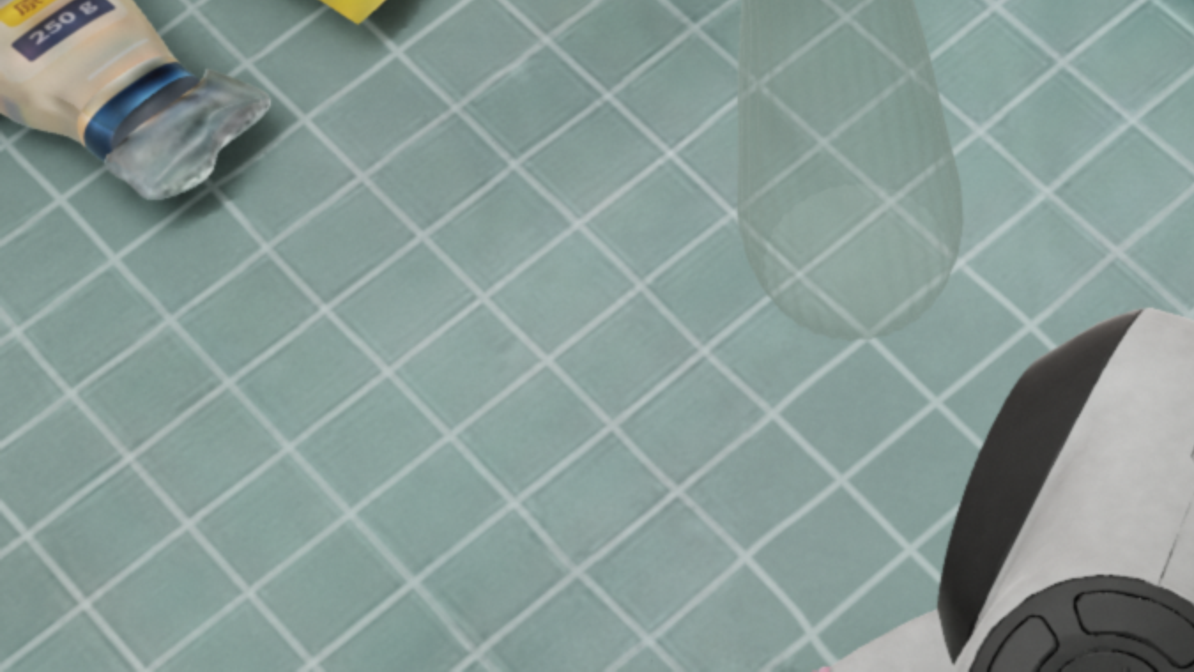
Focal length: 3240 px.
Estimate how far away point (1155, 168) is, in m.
1.282
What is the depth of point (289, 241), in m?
1.302
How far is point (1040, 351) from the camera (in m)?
1.242
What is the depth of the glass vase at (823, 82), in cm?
115.7
